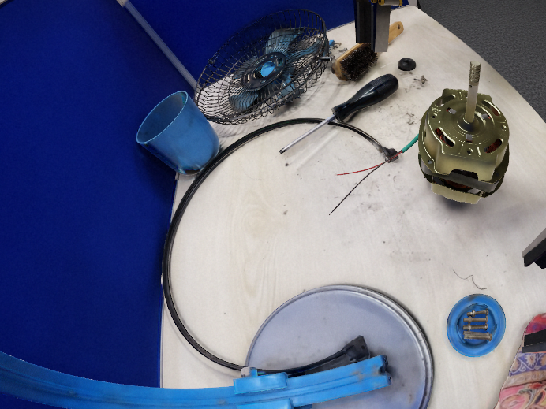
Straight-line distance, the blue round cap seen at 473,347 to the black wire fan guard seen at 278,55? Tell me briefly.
Around 55.9 cm, point to point.
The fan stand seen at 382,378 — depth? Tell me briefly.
Somewhere near 18.2 cm.
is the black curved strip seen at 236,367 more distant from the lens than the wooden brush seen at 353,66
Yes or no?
no
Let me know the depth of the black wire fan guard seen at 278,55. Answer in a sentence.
Its depth is about 51.4 cm.
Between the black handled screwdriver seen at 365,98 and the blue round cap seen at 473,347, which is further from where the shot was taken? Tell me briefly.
the black handled screwdriver
